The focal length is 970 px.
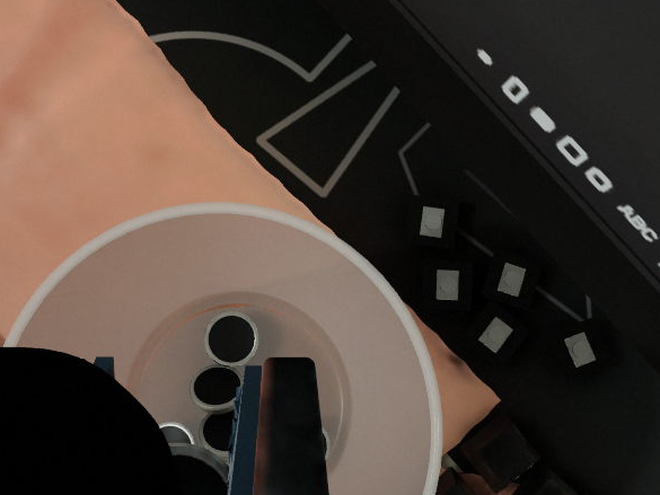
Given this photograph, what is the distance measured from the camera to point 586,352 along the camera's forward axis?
0.966 feet

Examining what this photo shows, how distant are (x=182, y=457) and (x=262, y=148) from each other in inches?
7.83

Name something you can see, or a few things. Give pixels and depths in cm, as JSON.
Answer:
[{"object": "grey square", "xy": [457, 282], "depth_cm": 29.6}, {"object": "dark spare keycap", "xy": [508, 449], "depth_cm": 28.9}]

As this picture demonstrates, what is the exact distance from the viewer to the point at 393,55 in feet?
0.584

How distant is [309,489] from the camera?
87 mm

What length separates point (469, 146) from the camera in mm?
179

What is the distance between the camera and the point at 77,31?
30.7 cm

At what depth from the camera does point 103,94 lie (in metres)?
0.305

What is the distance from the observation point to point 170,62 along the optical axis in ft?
1.013

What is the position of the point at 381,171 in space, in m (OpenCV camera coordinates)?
(0.016, -0.024, 0.308)

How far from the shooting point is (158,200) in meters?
0.302

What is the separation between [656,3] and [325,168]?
183 millimetres

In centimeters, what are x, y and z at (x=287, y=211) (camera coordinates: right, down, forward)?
(-1.4, -1.1, 30.4)

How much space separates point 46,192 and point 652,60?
21.2 cm

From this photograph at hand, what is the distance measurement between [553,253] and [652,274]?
0.81 inches
